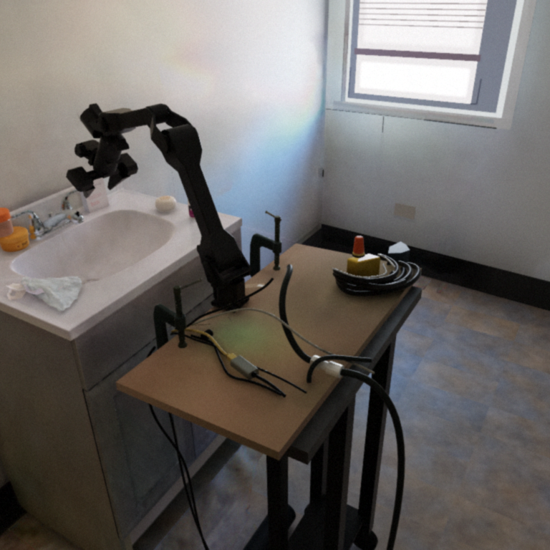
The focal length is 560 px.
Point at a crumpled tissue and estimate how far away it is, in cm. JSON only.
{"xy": [56, 288], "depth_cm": 118.4}
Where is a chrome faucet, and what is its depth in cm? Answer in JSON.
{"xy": [57, 223], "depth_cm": 144.8}
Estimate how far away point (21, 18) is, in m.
1.341
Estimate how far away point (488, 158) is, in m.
2.486
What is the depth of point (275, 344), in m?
1.117
